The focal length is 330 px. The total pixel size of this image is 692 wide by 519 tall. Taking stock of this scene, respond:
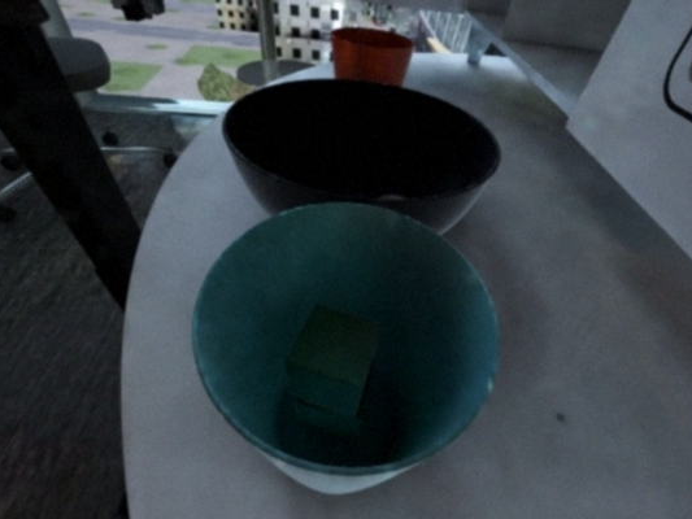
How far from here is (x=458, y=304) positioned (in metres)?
0.101

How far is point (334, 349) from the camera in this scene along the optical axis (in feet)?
0.352

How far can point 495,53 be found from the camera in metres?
1.173

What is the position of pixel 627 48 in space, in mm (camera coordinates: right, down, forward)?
(165, -123, 179)

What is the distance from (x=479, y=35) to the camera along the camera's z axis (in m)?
0.555

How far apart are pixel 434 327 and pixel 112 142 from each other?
204.9 cm

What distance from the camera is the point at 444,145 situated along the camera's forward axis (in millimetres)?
253

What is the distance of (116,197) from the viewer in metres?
0.506

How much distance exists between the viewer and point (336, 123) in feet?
0.914

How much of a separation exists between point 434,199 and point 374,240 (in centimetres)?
4.8

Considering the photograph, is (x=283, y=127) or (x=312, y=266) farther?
(x=283, y=127)

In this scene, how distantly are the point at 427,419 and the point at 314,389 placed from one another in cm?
3.9

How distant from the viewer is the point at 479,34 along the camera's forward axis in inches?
21.82

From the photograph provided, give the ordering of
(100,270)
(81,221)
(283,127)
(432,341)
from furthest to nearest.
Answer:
(100,270) > (81,221) > (283,127) > (432,341)

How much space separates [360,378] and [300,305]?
0.045 meters

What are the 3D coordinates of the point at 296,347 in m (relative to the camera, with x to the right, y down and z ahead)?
(-0.015, 0.028, 0.107)

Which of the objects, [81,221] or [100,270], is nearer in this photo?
[81,221]
